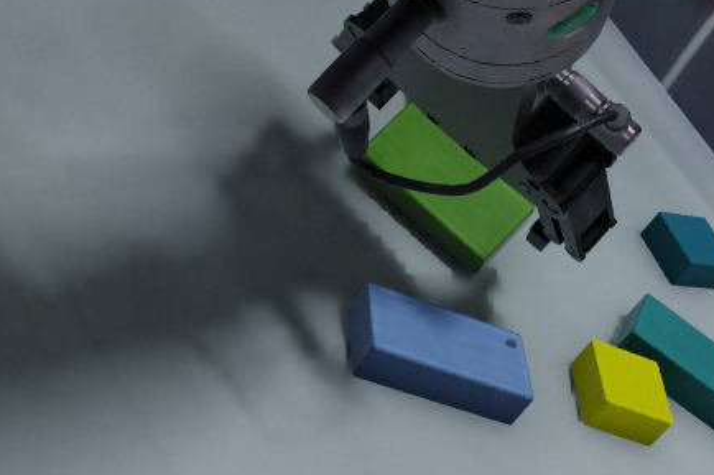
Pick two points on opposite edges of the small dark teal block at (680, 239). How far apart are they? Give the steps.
Actual size ~ 4.0 cm
Opposite edges: (662, 212), (712, 288)
Size in pixels = sqrt((712 - 662)**2 + (288 - 212)**2) = 91 px
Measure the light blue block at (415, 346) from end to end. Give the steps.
Actual size ~ 6.3 cm
Opposite edges: (348, 324), (531, 385)
Size in pixels = sqrt((531 - 348)**2 + (385 - 324)**2) = 193 px
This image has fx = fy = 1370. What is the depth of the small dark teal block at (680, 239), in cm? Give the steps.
Distance = focal length * actual size / size in pixels = 1370 * 4.0 / 91 = 60.2 cm
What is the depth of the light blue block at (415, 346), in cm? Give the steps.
Distance = focal length * actual size / size in pixels = 1370 * 6.3 / 193 = 44.7 cm
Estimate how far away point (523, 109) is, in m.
0.372
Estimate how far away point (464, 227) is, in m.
0.489
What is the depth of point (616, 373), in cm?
48.2
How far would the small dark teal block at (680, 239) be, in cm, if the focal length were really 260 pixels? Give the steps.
Distance = focal length * actual size / size in pixels = 260 * 4.0 / 91 = 11.4 cm
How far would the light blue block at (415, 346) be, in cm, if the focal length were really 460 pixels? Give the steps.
Distance = focal length * actual size / size in pixels = 460 * 6.3 / 193 = 15.0 cm
